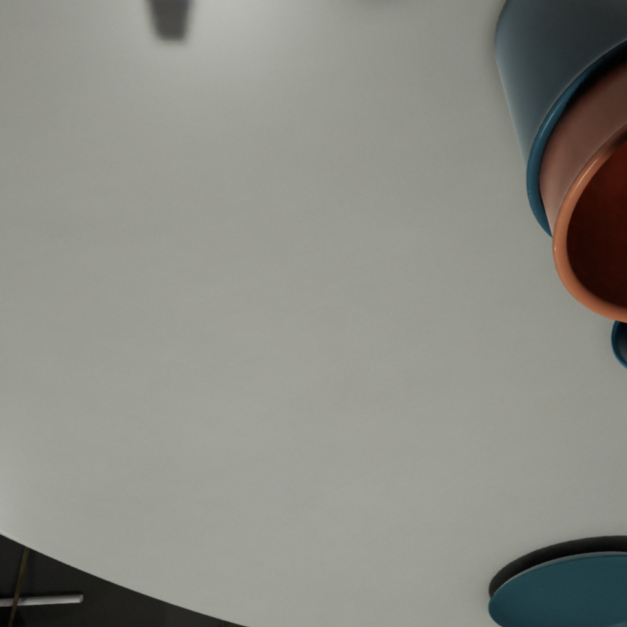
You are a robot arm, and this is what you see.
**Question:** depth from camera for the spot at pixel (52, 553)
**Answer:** 30.0 cm

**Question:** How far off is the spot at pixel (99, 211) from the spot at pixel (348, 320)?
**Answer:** 7.8 cm

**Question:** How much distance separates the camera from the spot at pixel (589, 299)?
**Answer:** 9.4 cm

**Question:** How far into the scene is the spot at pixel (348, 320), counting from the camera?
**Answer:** 19.4 cm

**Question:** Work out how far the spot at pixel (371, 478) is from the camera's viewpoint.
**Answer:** 25.5 cm

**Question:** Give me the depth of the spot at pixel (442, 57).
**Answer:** 13.8 cm

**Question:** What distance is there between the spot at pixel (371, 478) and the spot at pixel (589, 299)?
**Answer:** 17.5 cm

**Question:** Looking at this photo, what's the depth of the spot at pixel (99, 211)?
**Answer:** 16.6 cm

